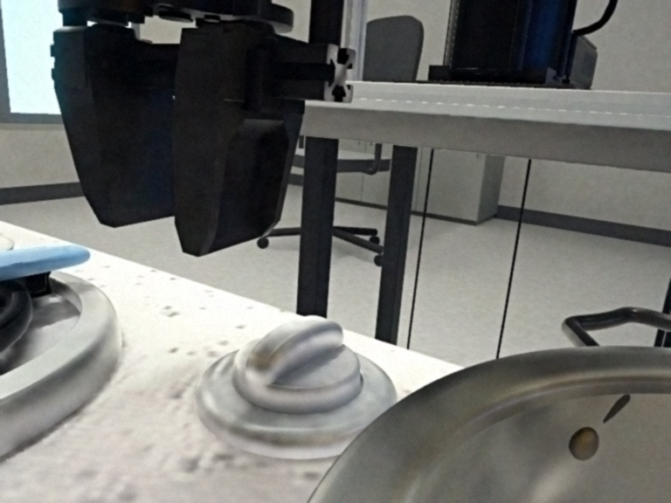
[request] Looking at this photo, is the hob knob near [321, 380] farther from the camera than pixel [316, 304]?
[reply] No.
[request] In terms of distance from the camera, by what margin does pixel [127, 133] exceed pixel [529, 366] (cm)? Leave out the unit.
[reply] 7.6
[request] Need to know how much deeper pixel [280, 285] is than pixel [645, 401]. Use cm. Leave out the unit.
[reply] 201.2
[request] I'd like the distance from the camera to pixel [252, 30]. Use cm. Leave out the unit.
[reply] 10.7
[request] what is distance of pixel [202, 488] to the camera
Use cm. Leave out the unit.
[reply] 10.9
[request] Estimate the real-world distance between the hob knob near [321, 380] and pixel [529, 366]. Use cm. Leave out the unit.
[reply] 7.6
